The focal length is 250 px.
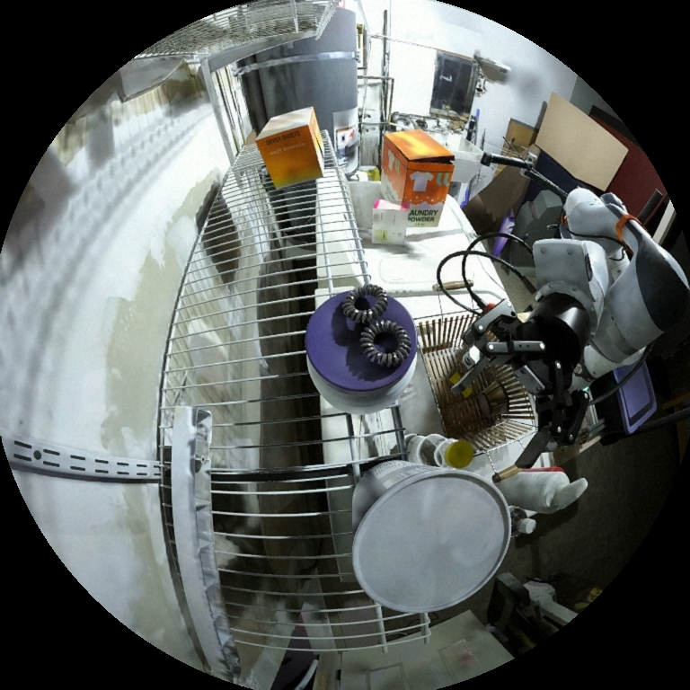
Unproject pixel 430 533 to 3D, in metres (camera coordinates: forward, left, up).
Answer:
(0.089, -0.041, -0.091)

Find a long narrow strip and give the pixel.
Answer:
[188,504]

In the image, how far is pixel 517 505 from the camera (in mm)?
339

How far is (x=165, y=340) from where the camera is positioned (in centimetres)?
31.7

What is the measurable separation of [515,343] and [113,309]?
1.422ft

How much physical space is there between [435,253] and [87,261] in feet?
2.792

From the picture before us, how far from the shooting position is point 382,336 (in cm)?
18.8

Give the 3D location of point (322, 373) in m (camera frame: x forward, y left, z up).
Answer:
(0.179, 0.017, -0.021)

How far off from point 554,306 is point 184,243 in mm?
578

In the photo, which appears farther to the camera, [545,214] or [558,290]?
[545,214]

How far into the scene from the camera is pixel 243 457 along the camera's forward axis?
1.721ft

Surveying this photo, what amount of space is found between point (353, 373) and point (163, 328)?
32.5 cm

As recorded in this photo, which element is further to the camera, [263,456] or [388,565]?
[263,456]

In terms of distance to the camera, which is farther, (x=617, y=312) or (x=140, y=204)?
(x=140, y=204)

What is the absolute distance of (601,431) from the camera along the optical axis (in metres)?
0.571

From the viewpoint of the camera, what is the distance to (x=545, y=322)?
0.588 ft

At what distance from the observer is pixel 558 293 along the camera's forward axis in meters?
0.184

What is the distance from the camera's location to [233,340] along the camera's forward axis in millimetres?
601

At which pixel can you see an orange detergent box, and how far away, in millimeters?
(421, 181), 628 millimeters
